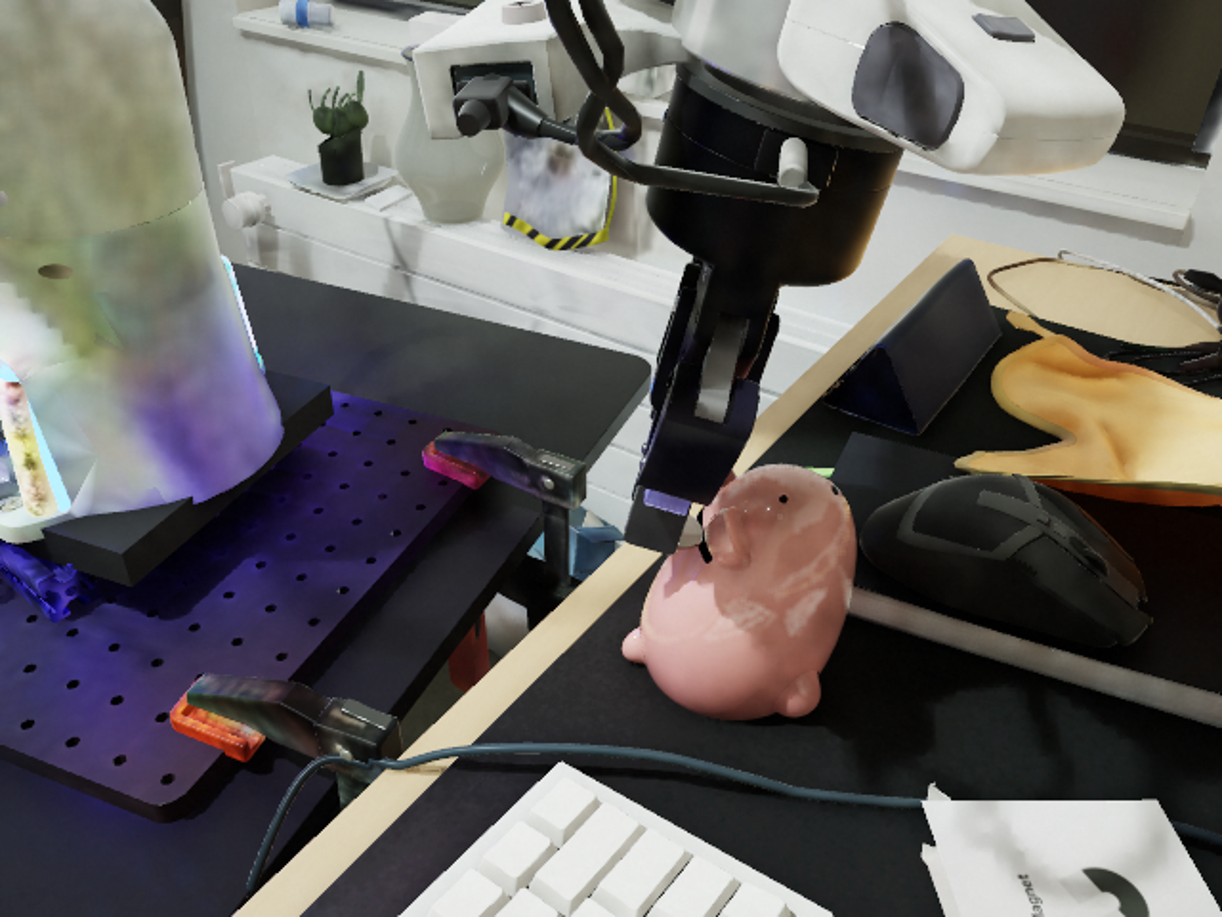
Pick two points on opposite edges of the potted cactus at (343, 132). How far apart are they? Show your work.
Physical size ≈ 12.7 cm
Edge pixels: (336, 86), (352, 183)
Apparent size = √((352 − 336)² + (183 − 86)²) = 98 px
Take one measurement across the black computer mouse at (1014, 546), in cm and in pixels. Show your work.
Physical size ≈ 6.8 cm
Edge pixels: (995, 618), (1033, 481)
Apparent size = √((1033 − 995)² + (618 − 481)²) = 142 px
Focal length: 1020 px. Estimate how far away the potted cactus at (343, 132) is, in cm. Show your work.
Distance = focal length × physical size / apparent size = 1020 × 12.7 / 98 = 132.2 cm
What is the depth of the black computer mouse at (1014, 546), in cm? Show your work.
Distance = focal length × physical size / apparent size = 1020 × 6.8 / 142 = 48.8 cm
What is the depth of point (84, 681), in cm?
46.7
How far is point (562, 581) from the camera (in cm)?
61.5
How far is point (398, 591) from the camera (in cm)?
54.1
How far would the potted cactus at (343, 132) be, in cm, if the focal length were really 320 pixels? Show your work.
Distance = focal length × physical size / apparent size = 320 × 12.7 / 98 = 41.5 cm
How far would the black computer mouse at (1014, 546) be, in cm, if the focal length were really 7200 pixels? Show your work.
Distance = focal length × physical size / apparent size = 7200 × 6.8 / 142 = 344.8 cm
